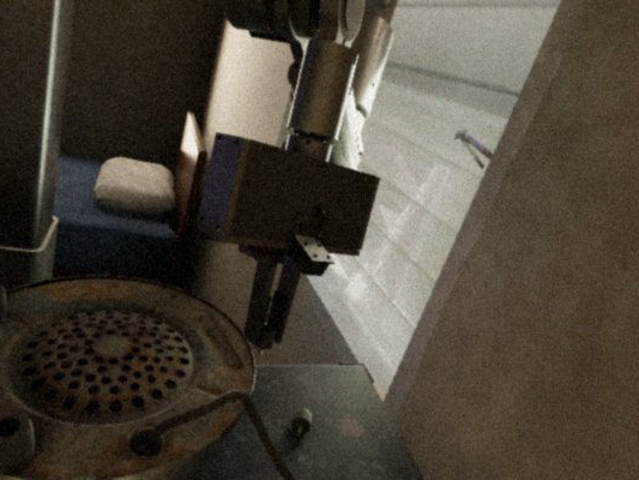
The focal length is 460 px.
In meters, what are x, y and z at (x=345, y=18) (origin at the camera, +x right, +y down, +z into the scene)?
(0.022, -0.186, 0.385)

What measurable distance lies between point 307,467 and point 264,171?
0.286 meters

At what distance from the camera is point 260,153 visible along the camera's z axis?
1.172 feet

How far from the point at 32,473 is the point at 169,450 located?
2.30 inches

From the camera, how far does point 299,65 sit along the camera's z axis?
0.452m

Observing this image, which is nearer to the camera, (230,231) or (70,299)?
(70,299)

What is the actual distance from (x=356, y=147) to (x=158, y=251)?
1802 mm

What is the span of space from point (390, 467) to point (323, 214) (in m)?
0.271

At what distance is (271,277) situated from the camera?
41.3 cm

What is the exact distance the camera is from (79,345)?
0.892 ft

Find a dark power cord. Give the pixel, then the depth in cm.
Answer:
[249,409], 26.3 cm

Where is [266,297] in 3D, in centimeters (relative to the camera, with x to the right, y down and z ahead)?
(-4.8, 5.2, 41.5)

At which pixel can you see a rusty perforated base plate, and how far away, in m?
(92, 444), 0.222 m

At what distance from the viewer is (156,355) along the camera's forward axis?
0.930 feet

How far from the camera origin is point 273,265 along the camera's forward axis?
0.411m

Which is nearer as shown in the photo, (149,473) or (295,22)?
(149,473)

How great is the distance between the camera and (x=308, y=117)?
38.9 centimetres

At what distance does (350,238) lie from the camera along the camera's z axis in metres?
0.452

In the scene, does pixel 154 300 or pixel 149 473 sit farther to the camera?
pixel 154 300
